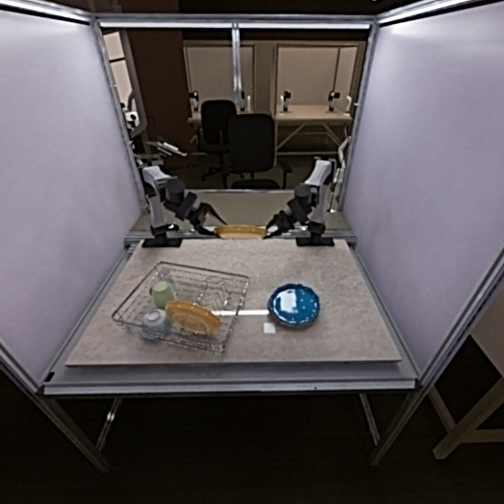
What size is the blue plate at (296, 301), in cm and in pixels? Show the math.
True span ≈ 19.2 cm
Opposite edges: (269, 303), (320, 305)
Span in pixels = √((320 - 269)² + (305 - 303)²) = 51 px
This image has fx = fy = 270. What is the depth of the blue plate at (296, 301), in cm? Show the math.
Depth = focal length × true span / span in pixels = 270 × 19.2 / 51 = 101.6 cm
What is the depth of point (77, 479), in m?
1.213
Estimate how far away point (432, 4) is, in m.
0.807
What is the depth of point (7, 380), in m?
1.580
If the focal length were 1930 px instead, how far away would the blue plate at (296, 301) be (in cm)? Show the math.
Depth = focal length × true span / span in pixels = 1930 × 19.2 / 51 = 726.6 cm
